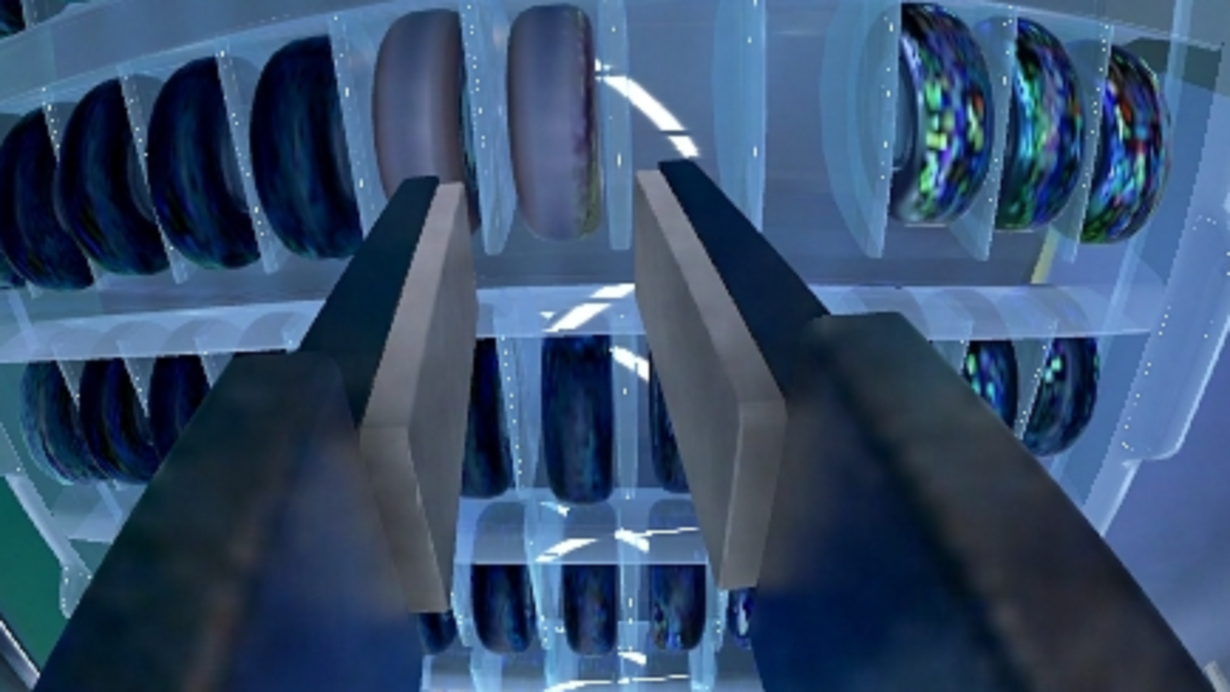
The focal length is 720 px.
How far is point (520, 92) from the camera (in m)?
0.107
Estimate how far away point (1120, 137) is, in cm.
10.4
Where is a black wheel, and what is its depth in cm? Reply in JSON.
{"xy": [556, 52], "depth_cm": 10.7}
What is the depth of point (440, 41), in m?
0.109
